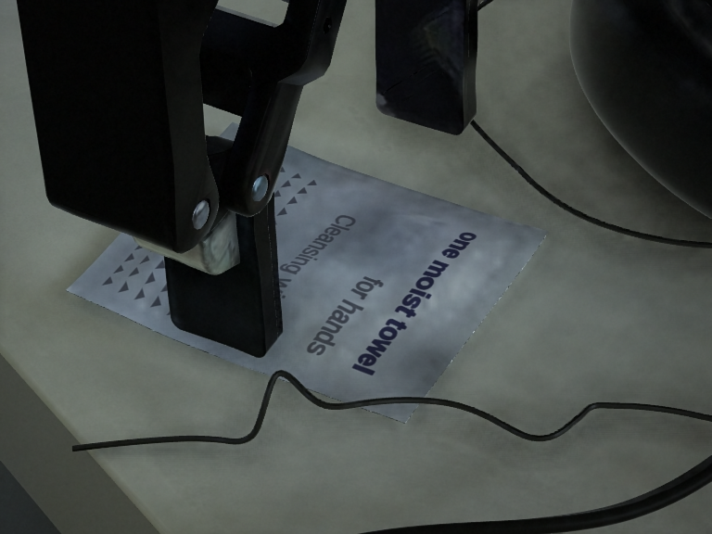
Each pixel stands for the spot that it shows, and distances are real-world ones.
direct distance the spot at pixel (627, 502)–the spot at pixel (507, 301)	7.7cm.
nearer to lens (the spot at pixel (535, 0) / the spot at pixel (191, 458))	The spot at pixel (191, 458).
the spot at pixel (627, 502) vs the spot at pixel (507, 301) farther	The spot at pixel (507, 301).
